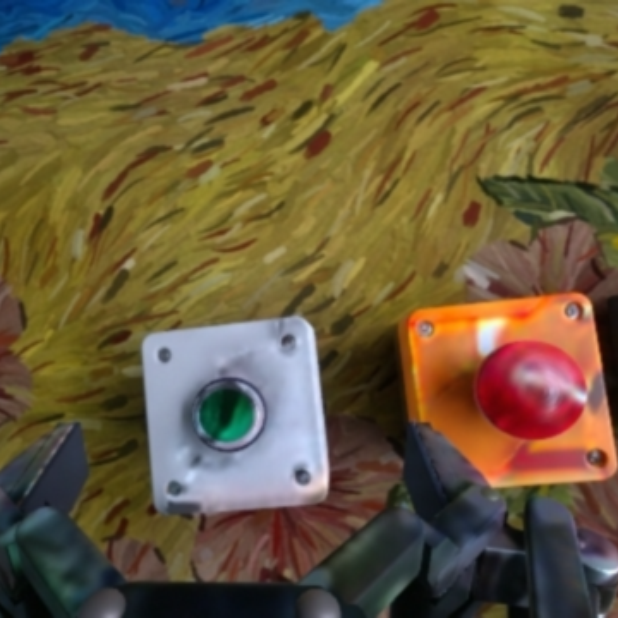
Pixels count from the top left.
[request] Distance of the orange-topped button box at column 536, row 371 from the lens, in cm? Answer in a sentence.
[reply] The distance from the camera to the orange-topped button box at column 536, row 371 is 18 cm.
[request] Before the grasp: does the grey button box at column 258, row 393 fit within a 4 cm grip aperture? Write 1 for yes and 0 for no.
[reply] 0
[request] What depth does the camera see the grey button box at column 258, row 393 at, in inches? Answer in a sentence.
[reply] The depth of the grey button box at column 258, row 393 is 8 in.
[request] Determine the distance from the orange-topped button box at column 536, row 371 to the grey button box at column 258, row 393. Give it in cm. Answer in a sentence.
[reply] The actual distance between the orange-topped button box at column 536, row 371 and the grey button box at column 258, row 393 is close to 10 cm.
